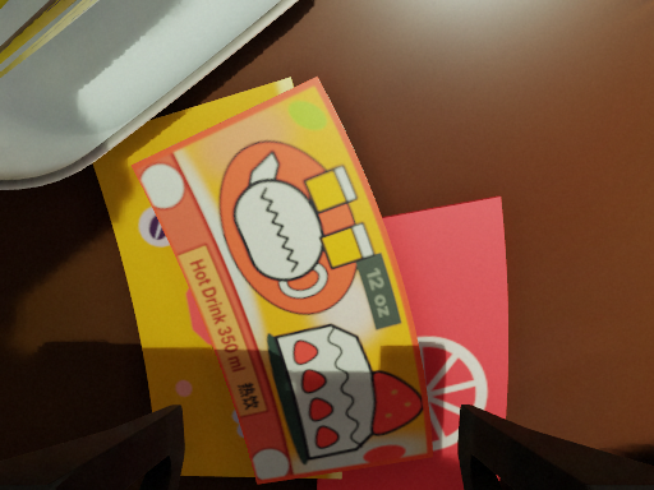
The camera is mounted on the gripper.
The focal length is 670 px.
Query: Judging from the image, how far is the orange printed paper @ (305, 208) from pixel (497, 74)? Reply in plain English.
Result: ~63 millimetres
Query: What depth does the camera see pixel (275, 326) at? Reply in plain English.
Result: Approximately 192 millimetres.
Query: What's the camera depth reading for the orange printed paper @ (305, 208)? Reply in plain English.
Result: The camera is 183 millimetres from the orange printed paper @ (305, 208).
